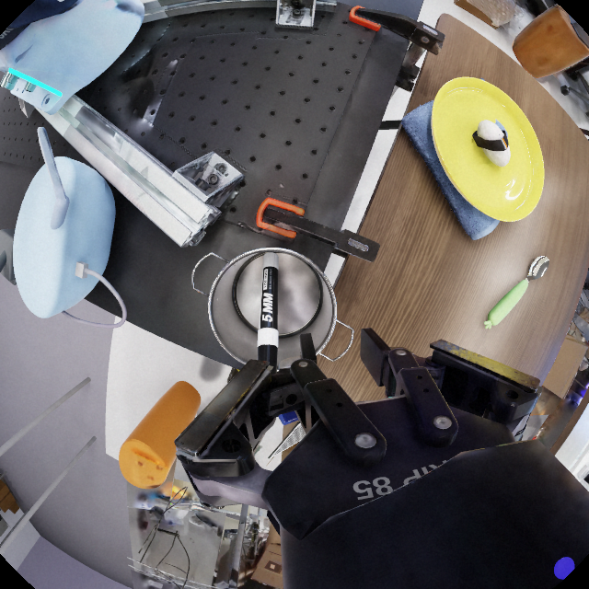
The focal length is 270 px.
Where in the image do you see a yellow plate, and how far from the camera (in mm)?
(513, 196), 243 mm

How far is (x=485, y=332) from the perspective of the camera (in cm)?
30.6

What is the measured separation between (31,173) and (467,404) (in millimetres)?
525

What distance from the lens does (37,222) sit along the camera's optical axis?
0.145m

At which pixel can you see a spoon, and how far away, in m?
[537,267], 0.280 m

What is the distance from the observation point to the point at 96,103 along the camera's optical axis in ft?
0.667

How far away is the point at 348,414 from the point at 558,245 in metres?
0.466

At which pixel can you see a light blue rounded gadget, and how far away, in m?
[72,205], 0.155 m

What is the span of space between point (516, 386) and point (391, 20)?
0.343m

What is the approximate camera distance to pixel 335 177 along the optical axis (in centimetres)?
23.9

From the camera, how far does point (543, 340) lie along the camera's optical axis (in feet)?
1.020

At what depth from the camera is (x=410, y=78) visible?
0.823 feet

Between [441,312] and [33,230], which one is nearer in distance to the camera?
[33,230]

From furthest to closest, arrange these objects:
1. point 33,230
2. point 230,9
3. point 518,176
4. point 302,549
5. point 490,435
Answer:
point 518,176 → point 230,9 → point 33,230 → point 490,435 → point 302,549

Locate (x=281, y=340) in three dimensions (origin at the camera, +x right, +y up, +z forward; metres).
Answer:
(-0.013, -0.045, 0.260)

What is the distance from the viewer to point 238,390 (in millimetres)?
94

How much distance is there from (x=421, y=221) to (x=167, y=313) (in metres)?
0.300

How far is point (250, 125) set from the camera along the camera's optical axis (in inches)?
8.55

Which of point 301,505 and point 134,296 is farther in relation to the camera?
point 134,296

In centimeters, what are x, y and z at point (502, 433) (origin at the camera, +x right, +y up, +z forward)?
(6.8, -4.6, 6.1)
